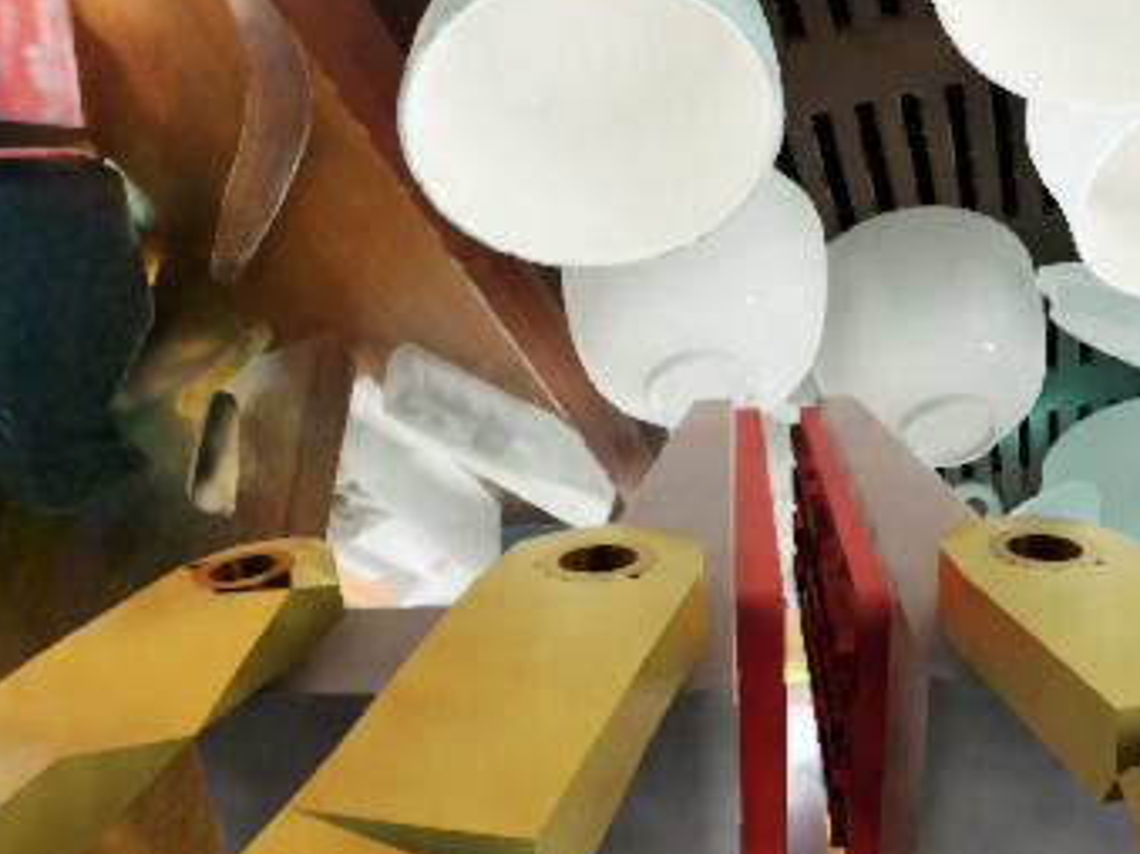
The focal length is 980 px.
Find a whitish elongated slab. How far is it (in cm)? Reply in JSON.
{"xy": [546, 452], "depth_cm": 34.5}
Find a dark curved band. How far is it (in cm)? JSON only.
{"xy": [260, 173], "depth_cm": 21.0}
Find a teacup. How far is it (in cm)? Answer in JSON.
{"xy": [576, 122], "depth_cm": 18.4}
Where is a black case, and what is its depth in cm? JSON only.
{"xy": [79, 277], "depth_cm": 21.7}
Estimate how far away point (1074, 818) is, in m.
0.047
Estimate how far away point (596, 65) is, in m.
0.179
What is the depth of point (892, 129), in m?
0.204
